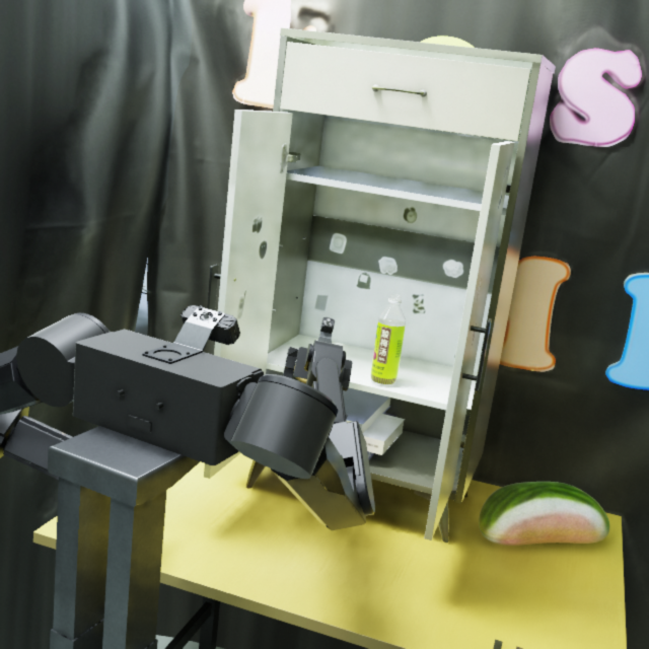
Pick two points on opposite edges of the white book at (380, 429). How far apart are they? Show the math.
Physical size: about 7.0 cm
Edges: (372, 422), (393, 442)
Size in pixels = sqrt((393 - 372)^2 + (442 - 422)^2) = 29 px
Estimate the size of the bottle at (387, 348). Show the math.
Physical size: about 21.3 cm
Edges: (382, 386), (396, 294)
Size in pixels = sqrt((396 - 382)^2 + (386 - 294)^2) = 93 px
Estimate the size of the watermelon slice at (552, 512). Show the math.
Physical size: about 28.7 cm
Edges: (479, 514), (604, 511)
Size in pixels = sqrt((604 - 479)^2 + (514 - 511)^2) = 125 px
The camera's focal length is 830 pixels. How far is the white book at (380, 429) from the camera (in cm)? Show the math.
Depth = focal length * physical size / size in pixels = 830 * 7.0 / 29 = 200.3 cm
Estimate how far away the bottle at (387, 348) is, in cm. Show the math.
Depth = focal length * physical size / size in pixels = 830 * 21.3 / 93 = 190.1 cm
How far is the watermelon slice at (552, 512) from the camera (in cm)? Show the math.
Depth = focal length * physical size / size in pixels = 830 * 28.7 / 125 = 190.6 cm
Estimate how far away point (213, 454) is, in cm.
114.5
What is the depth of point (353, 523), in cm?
146.0
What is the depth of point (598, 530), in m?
1.920
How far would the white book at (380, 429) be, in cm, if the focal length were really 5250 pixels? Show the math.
Depth = focal length * physical size / size in pixels = 5250 * 7.0 / 29 = 1267.2 cm
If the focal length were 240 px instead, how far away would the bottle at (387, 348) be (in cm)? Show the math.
Depth = focal length * physical size / size in pixels = 240 * 21.3 / 93 = 55.0 cm
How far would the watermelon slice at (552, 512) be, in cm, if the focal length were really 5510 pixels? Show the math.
Depth = focal length * physical size / size in pixels = 5510 * 28.7 / 125 = 1265.1 cm
